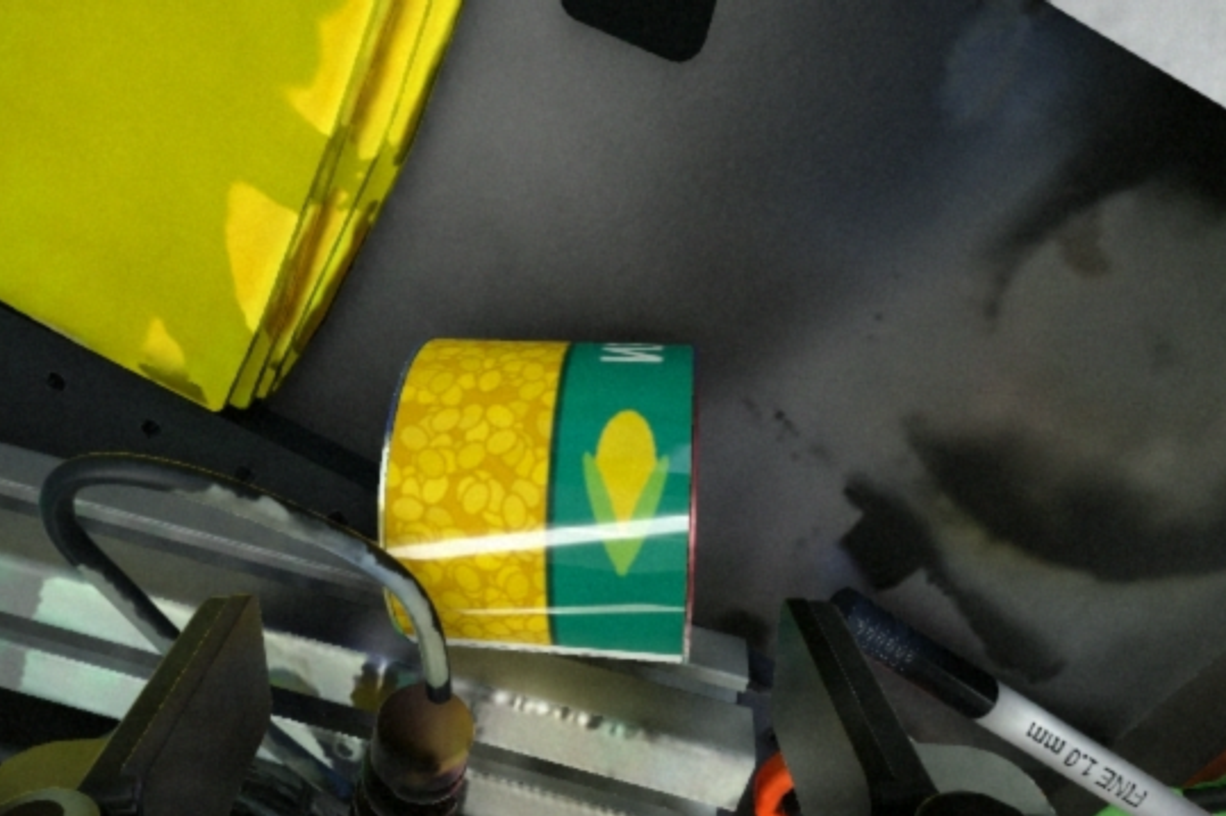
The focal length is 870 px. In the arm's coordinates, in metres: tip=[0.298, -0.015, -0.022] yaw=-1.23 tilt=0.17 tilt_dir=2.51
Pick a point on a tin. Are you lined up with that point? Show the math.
Tin: pixel (522, 539)
Going straight down, the gripper lands at: (540, 555)
Error right in the picture ≈ -0.003 m
Error up in the picture ≈ 0.002 m
Picture right, in the arm's axes = (cos(yaw), sin(yaw)) = (cos(-1.23), sin(-1.23)) = (0.334, -0.942)
Picture up, in the arm's axes = (-sin(yaw), cos(yaw)) = (0.942, 0.334)
Move = error right × picture right + error up × picture up = -0.003 × (0.334, -0.942) + 0.002 × (0.942, 0.334) = (0.001, 0.003) m
New position = tip + move = (0.298, -0.015) + (0.001, 0.003) = (0.299, -0.012) m
Length of the move = √(0.001² + 0.003²) = 0.003 m
Lined up (within 0.02 m)? 0.003 < 0.02, so yes
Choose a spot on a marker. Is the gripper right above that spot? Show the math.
Marker: pixel (1149, 798)
Going straight down, the gripper lands at: (540, 555)
Error right in the picture ≈ 0.147 m
Error up in the picture ≈ -0.095 m
Picture right, in the arm's axes = (cos(yaw), sin(yaw)) = (cos(-1.23), sin(-1.23)) = (0.334, -0.942)
Picture up, in the arm's axes = (-sin(yaw), cos(yaw)) = (0.942, 0.334)
Move = error right × picture right + error up × picture up = 0.147 × (0.334, -0.942) + (-0.095) × (0.942, 0.334) = (-0.040, -0.170) m
New position = tip + move = (0.298, -0.015) + (-0.040, -0.170) = (0.258, -0.185) m
Length of the move = √((-0.040)² + (-0.170)²) = 0.175 m
Lined up (within 0.02 m)? 0.175 ≥ 0.02, so no
